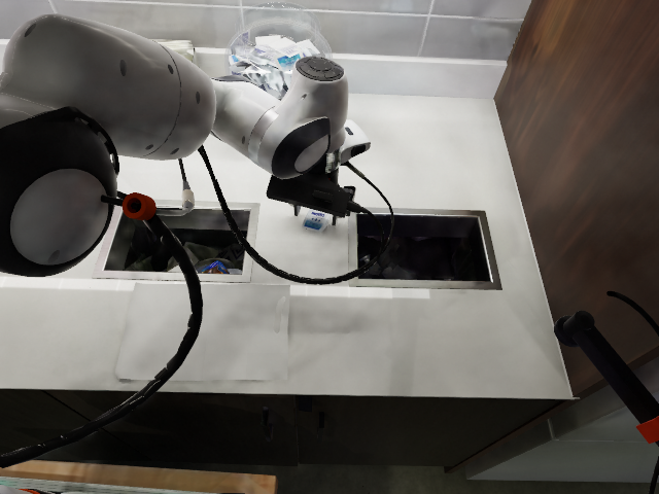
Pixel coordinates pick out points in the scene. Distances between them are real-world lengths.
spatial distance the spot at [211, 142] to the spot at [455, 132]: 57 cm
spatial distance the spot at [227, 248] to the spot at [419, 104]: 61 cm
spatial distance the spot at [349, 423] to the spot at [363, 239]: 56 cm
